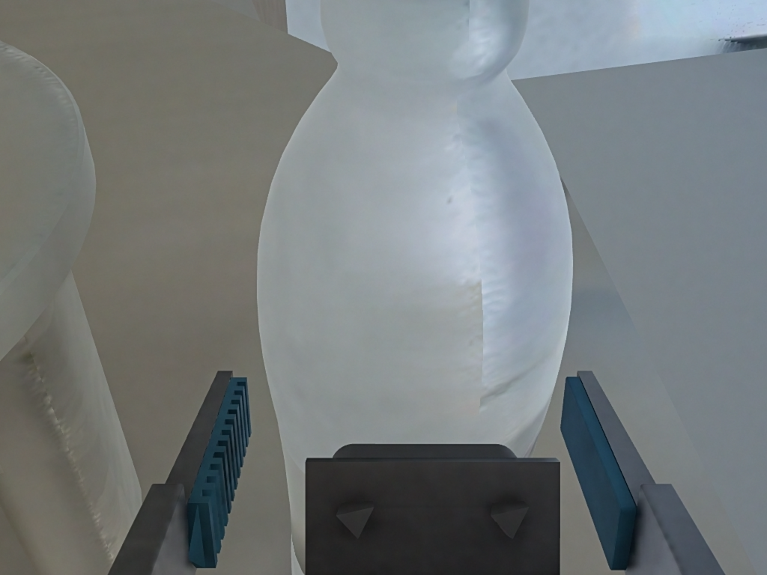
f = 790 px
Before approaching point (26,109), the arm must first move 8.9 cm to the left and 6.8 cm up.
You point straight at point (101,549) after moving 8.7 cm to the left and 5.7 cm down.
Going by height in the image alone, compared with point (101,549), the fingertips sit higher.
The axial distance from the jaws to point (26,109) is 2.0 cm.
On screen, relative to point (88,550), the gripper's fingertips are higher.
